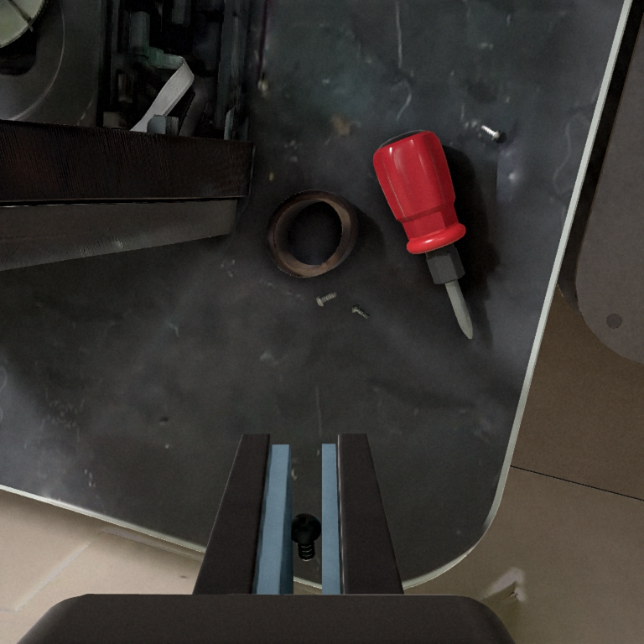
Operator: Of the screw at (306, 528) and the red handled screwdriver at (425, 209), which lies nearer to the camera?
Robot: the screw
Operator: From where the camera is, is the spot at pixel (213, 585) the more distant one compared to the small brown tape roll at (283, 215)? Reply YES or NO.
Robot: NO
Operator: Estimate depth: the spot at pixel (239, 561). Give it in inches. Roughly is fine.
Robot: 3 in
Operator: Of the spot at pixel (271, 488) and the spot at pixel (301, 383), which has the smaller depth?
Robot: the spot at pixel (271, 488)
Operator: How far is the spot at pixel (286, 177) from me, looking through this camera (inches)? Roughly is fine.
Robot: 14 in
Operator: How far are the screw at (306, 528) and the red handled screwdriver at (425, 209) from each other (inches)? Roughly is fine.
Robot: 9 in
